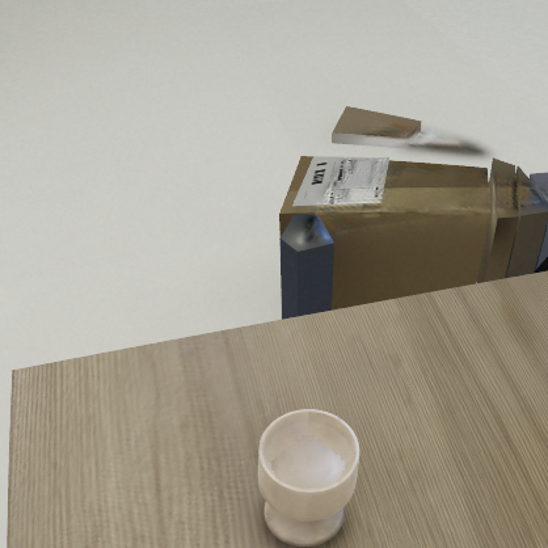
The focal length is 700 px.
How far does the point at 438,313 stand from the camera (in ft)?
1.510

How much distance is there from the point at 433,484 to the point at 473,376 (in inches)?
3.31

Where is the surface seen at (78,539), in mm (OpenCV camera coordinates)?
(-100, 139, 335)

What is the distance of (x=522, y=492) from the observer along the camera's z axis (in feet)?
1.168

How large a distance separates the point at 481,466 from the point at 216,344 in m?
0.181

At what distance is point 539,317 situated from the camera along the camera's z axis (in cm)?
45.7

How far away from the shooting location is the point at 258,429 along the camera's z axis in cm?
39.1

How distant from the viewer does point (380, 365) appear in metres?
0.427

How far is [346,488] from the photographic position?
0.305 meters

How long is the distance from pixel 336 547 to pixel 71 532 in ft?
0.458

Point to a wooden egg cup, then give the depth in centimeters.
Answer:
(315, 498), 29.7 centimeters

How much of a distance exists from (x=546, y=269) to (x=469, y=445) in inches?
7.39

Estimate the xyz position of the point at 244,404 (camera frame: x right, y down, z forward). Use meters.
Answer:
(-0.017, 0.076, 0.405)

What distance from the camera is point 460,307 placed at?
0.465m

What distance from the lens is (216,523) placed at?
34.4 cm
